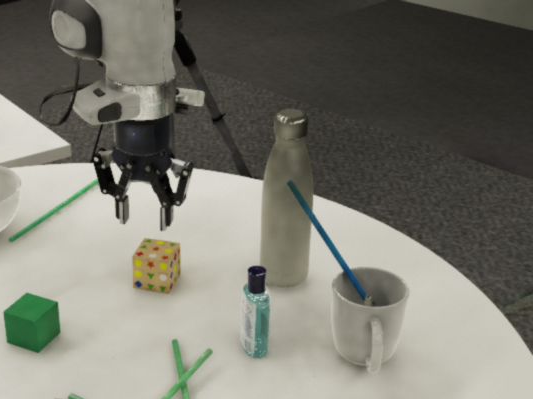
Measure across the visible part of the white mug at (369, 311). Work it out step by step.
Actual span ≈ 13.1 cm
Endpoints: (367, 368), (371, 267)
Span in pixels = √((371 - 367)² + (368 - 267)²) = 101 px
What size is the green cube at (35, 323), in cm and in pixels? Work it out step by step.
Actual span ≈ 8.0 cm
Endpoints: (3, 313), (60, 331)
Span in pixels = √((60 - 3)² + (331 - 313)²) = 60 px
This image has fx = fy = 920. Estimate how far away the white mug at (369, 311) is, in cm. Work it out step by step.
Depth = focal length × actual span / span in pixels = 920 × 13.1 / 101 = 119.3 cm
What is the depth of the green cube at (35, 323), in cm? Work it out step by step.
Depth = focal length × actual span / span in pixels = 920 × 8.0 / 60 = 122.7 cm
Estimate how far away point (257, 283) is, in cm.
111.1
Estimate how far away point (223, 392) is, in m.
1.091
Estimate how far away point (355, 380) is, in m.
1.112
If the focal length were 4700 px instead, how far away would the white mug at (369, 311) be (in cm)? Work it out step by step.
Depth = focal length × actual span / span in pixels = 4700 × 13.1 / 101 = 609.6 cm
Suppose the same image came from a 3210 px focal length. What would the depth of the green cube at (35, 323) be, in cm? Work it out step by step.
Depth = focal length × actual span / span in pixels = 3210 × 8.0 / 60 = 428.0 cm
